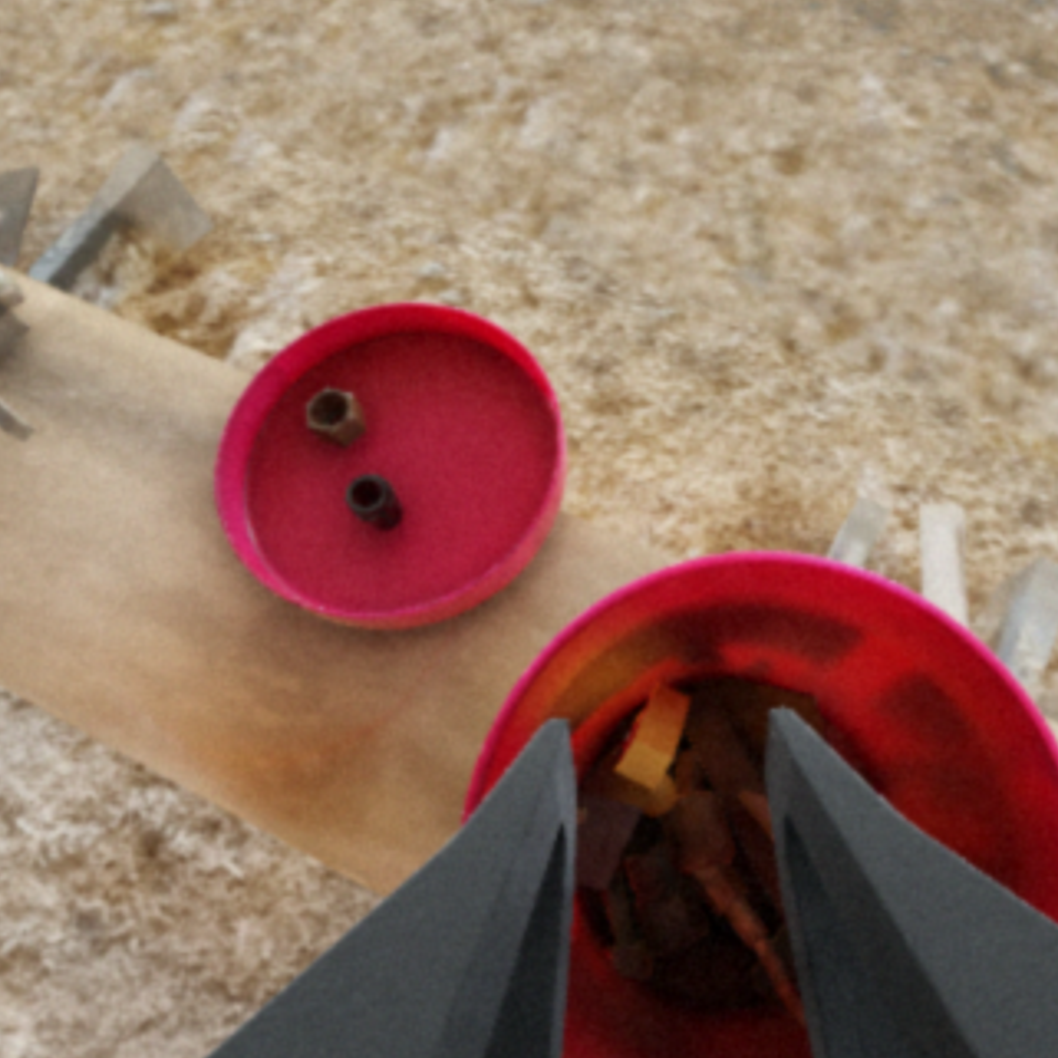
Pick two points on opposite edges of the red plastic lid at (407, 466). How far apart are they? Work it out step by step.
Physical size: about 12.2 cm
Edges: (214, 466), (566, 466)
Size in pixels = 566 - 214 = 352 px
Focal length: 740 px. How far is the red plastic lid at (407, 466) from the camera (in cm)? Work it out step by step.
Depth = focal length * physical size / size in pixels = 740 * 12.2 / 352 = 25.6 cm
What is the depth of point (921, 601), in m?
0.145
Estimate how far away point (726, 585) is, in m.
0.161
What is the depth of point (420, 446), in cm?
26.8
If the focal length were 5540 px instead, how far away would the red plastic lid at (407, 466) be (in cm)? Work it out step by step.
Depth = focal length * physical size / size in pixels = 5540 * 12.2 / 352 = 192.0 cm
